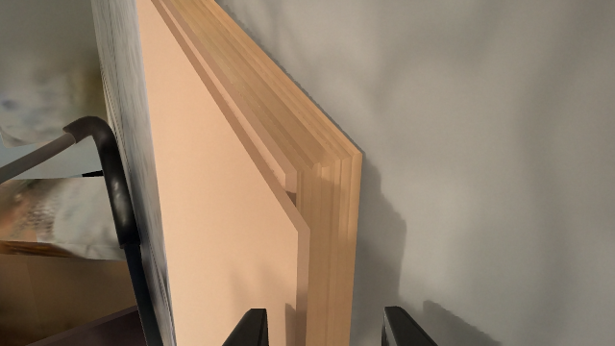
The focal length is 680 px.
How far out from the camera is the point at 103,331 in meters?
0.767

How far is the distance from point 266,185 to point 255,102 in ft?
0.142

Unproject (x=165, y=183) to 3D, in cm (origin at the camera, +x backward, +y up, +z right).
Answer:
(-22.9, -0.3, -4.7)

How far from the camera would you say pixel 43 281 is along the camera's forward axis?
849 mm

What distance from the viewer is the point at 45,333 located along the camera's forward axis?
875 mm

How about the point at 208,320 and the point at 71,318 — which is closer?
the point at 208,320

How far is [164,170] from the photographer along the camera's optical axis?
0.740 ft

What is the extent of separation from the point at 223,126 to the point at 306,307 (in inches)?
1.63

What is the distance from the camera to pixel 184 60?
15.8cm

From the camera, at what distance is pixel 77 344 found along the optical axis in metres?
0.755

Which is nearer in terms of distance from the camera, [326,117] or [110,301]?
[326,117]

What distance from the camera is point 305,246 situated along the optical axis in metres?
0.104

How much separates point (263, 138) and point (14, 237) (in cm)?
70.4

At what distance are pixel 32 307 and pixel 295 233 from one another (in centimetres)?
84.4

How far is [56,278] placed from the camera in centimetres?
85.0

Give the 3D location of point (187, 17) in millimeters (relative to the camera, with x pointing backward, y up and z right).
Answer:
(-204, 46, -36)

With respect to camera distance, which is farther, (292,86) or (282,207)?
(292,86)
